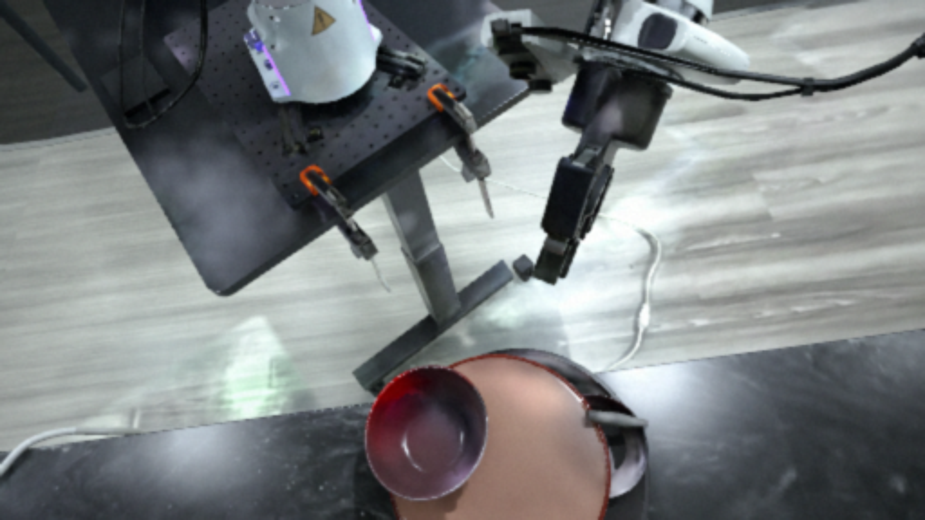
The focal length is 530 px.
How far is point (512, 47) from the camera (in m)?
0.392
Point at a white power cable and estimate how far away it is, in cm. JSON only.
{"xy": [640, 324], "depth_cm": 141.5}
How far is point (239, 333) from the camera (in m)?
1.537
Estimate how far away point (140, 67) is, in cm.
86.3
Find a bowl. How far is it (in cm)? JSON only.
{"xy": [412, 421], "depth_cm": 48.6}
